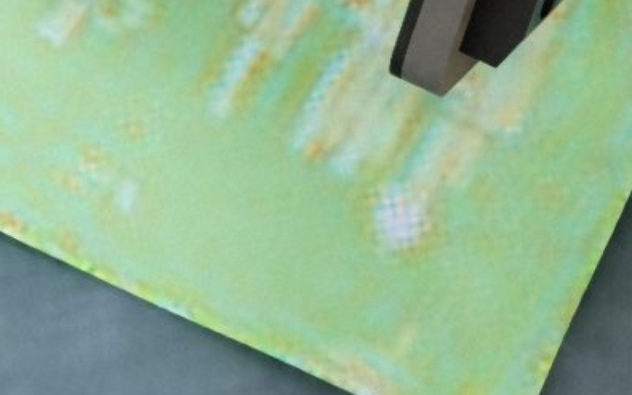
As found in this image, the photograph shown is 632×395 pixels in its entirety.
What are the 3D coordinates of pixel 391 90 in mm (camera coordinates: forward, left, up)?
(492, -9, 13)

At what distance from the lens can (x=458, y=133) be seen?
19.35 inches

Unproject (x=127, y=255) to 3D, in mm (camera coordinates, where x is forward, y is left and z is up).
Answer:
(491, 23, -7)

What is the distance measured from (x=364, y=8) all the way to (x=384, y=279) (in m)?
0.034

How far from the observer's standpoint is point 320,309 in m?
0.487

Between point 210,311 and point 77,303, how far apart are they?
16 millimetres

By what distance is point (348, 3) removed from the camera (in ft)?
1.625

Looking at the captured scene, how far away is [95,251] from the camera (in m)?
0.491

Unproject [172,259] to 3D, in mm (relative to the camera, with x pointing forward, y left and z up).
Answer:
(490, 17, -8)

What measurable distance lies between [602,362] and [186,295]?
0.167 ft

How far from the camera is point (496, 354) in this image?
0.485 metres

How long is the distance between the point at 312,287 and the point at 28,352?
0.116 feet

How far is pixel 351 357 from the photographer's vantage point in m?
0.485

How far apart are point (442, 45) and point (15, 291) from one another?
6.1cm

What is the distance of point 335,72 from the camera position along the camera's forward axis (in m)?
0.493

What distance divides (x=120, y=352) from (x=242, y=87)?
0.036 m

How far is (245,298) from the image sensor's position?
1.601 ft

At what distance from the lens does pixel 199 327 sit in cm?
48.9
